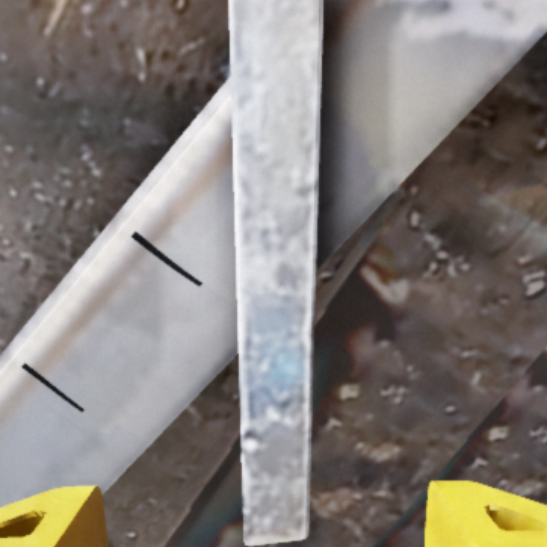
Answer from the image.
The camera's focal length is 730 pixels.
Operator: pointing line of jaws within 2 centimeters of the surface at (351, 59)
Write 1 for yes and 0 for no.
Robot: 0
Operator: What forward advance puts the fingertips level with the grey flat bar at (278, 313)?
Robot: 9.1 centimeters
Operator: For alignment with the grey flat bar, what lateral step should the arm take?
Robot: Right: 0.4 centimeters
Operator: Should the TCP slide left or right to align with the surface at (171, 345)?
Robot: Left
